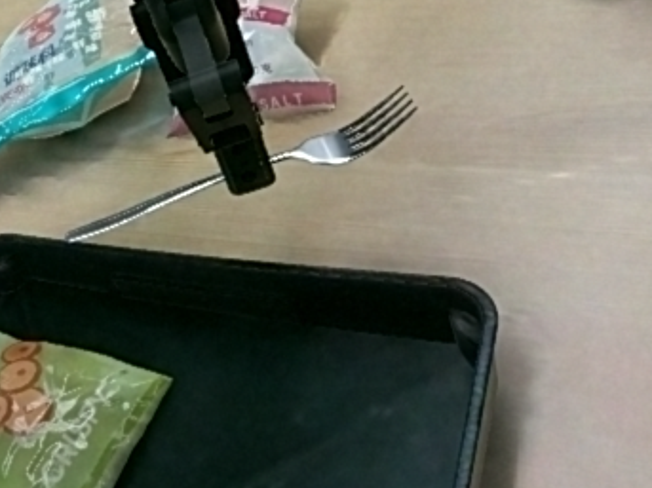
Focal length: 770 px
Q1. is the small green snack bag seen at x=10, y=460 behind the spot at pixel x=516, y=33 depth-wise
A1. No.

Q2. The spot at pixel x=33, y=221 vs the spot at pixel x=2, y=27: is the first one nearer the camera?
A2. Yes.

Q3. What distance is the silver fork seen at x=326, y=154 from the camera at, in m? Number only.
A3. 0.352

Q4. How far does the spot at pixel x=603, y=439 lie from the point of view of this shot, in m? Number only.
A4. 0.317

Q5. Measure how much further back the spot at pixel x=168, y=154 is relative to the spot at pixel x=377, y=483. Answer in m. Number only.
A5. 0.175

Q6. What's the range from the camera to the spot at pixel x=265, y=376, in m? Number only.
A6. 0.354

